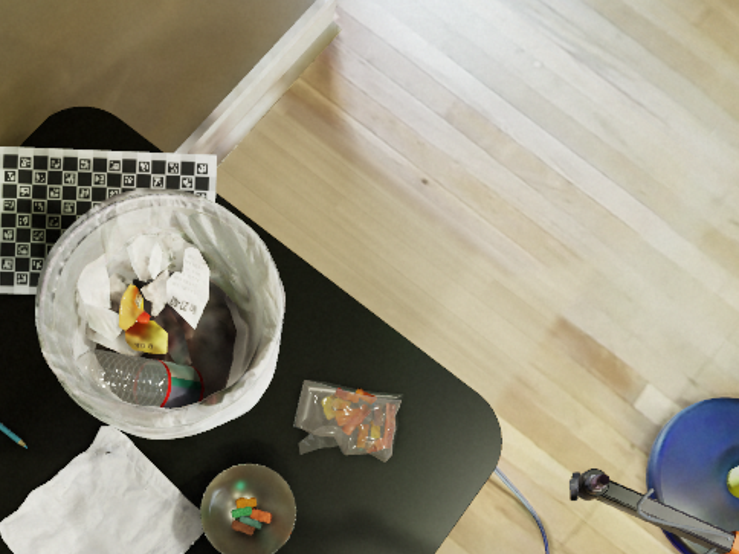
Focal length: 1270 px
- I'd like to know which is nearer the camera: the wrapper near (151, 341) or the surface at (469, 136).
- the wrapper near (151, 341)
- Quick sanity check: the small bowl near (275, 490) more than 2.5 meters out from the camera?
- no
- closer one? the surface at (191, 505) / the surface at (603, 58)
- the surface at (191, 505)
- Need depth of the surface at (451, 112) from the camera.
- 2.70 meters
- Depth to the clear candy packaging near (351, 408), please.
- 1.71 meters
